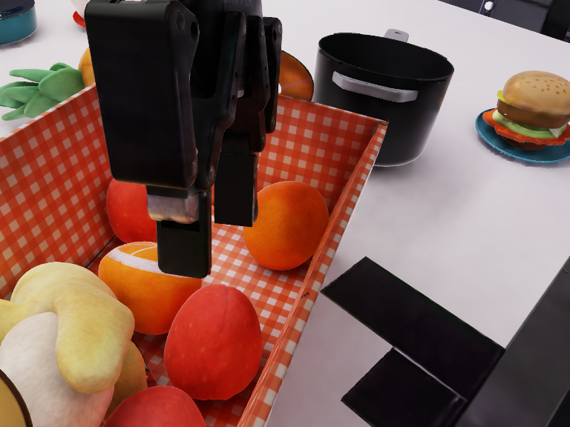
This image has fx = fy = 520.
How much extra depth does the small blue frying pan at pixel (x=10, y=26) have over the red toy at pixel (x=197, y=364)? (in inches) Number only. 12.7
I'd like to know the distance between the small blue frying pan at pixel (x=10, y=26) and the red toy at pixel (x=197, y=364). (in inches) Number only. 19.5
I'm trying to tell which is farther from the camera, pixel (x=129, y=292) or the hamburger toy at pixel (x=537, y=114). hamburger toy at pixel (x=537, y=114)
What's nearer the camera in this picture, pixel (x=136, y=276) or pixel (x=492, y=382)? pixel (x=136, y=276)
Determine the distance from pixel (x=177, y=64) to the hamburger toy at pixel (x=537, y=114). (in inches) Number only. 16.1
